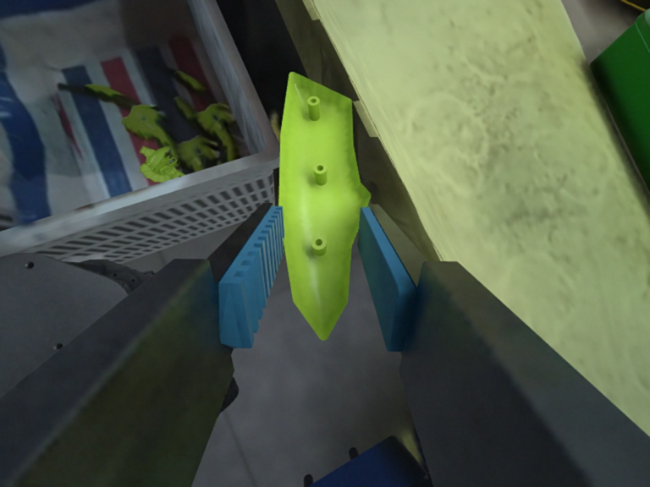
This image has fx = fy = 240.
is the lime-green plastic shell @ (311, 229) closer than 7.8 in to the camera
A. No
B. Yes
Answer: B
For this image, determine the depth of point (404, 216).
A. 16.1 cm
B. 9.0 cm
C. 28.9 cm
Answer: A
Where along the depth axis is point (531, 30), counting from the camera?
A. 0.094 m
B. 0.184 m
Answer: B
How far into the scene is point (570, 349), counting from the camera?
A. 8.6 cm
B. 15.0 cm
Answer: B
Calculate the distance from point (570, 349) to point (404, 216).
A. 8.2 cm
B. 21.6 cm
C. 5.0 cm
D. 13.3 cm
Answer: D
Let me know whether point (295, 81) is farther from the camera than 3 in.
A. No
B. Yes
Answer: B
